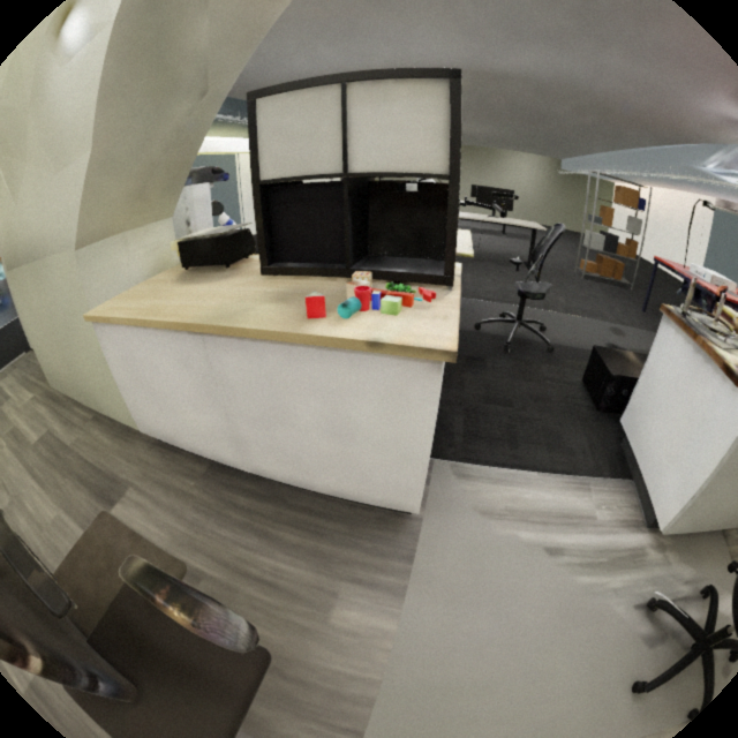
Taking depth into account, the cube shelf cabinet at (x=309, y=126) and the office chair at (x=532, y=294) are 1.902 m apart.
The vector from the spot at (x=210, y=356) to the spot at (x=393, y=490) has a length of 0.790 m.
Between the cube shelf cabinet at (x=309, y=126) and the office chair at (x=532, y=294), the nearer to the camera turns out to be the cube shelf cabinet.
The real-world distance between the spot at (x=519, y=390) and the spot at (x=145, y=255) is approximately 2.467 m.
